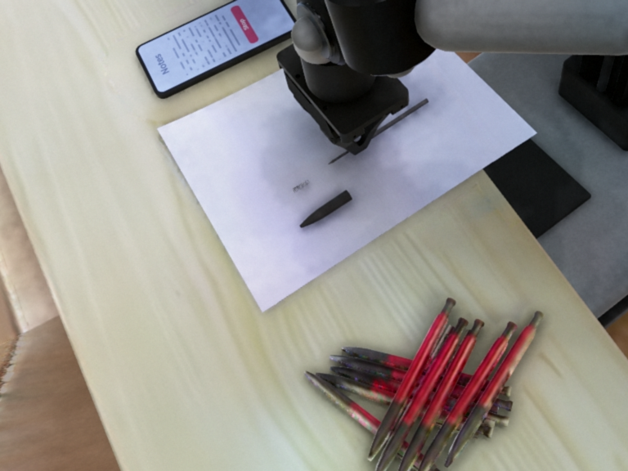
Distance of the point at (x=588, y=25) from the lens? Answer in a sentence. In this image, the depth of the point at (x=588, y=25) is roughly 41.8 cm.
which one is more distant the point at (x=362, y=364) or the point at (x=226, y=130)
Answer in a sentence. In this photo, of the point at (x=362, y=364) and the point at (x=226, y=130), the more distant one is the point at (x=226, y=130).
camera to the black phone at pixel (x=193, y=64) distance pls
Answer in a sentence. Looking through the camera, the black phone at pixel (x=193, y=64) is about 81.0 cm away.
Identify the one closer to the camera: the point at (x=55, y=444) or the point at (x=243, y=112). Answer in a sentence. Looking at the point at (x=55, y=444) and the point at (x=243, y=112), what sits nearer the lens is the point at (x=243, y=112).
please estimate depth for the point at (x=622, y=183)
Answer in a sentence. The distance between the lens and the point at (x=622, y=183) is 123.3 cm.
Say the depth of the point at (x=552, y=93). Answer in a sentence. Seen from the camera, the point at (x=552, y=93) lies at a depth of 132.4 cm.
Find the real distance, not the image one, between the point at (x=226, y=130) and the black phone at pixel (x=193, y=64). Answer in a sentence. The real-world distance between the point at (x=226, y=130) and the black phone at pixel (x=193, y=64) is approximately 8.7 cm.
